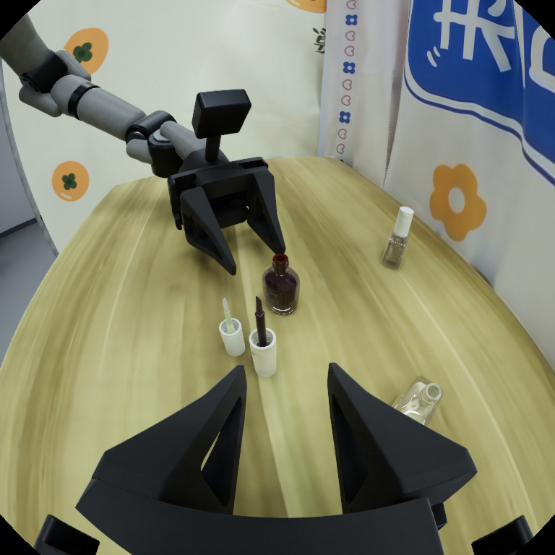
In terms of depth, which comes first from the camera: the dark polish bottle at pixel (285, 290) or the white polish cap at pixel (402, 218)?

The dark polish bottle.

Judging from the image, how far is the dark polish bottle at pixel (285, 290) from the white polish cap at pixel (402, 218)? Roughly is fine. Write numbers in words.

Fifteen centimetres.

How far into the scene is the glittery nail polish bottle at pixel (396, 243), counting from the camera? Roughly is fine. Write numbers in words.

Twenty-four centimetres.

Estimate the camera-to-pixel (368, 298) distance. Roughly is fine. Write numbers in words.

Twenty-three centimetres.

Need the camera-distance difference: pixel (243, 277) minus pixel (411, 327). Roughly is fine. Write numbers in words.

Five centimetres.

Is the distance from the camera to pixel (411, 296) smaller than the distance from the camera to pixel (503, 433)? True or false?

False.

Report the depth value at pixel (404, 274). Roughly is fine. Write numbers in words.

Twenty-six centimetres.

